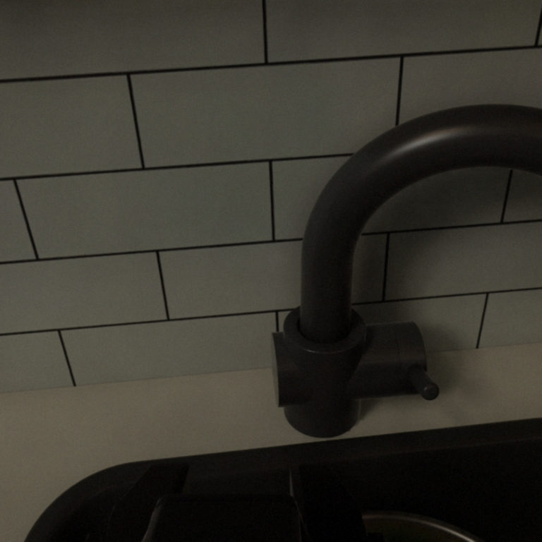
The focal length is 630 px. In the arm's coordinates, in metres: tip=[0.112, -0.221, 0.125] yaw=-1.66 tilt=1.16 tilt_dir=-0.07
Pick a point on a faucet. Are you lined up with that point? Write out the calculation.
Faucet: pixel (414, 159)
Where the gripper would land if lowered straight down: below the image
Gap right in the image: about 0.058 m
Gap up in the image: about 0.060 m
Image right, in the arm's axes = (cos(yaw), sin(yaw)) = (cos(-1.66), sin(-1.66)) = (-0.089, -0.996)
Image up, in the arm's axes = (-sin(yaw), cos(yaw)) = (0.996, -0.089)
Move = gap right * image right + gap up * image up = 0.058 * (-0.089, -0.996) + 0.060 * (0.996, -0.089) = (0.055, -0.063) m
New position = tip + move = (0.112, -0.221) + (0.055, -0.063) = (0.167, -0.284) m
Length of the move = sqrt(0.055^2 + (-0.063)^2) = 0.084 m
Lined up (within 0.02 m)? 0.084 >= 0.02, so no
